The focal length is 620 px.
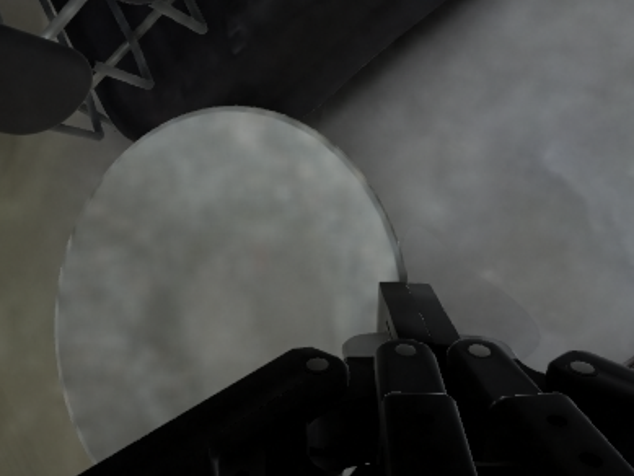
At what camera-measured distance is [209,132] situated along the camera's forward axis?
0.208 meters

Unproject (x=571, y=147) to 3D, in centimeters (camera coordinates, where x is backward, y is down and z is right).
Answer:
(-21.9, -3.1, 8.7)

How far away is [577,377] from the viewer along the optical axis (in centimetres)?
11.7

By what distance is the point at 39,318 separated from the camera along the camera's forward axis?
33.5cm

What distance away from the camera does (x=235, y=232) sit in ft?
0.748

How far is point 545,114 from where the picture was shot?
0.225 m

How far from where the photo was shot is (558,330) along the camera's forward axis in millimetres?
212

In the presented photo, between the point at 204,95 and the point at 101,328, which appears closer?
the point at 101,328

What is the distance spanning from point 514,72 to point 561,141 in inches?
1.25

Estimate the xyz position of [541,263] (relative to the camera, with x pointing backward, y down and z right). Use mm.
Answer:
(-218, 9, 78)

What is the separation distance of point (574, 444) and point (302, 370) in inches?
1.88

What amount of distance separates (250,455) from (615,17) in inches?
7.76

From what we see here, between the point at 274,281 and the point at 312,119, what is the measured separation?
0.085 metres

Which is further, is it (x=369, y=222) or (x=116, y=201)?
(x=116, y=201)

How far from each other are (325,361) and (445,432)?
0.033 metres

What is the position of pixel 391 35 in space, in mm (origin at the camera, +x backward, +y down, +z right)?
(-242, -77, 28)

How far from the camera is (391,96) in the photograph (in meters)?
0.254

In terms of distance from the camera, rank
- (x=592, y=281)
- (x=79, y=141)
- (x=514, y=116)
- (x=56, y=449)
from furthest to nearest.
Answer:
(x=79, y=141) > (x=56, y=449) > (x=514, y=116) > (x=592, y=281)

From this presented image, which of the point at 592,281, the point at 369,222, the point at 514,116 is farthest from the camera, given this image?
the point at 514,116

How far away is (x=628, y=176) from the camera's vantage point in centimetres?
20.9

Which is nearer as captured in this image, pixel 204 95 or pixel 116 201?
pixel 116 201

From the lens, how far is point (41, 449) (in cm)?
32.1

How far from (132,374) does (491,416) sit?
0.163 metres
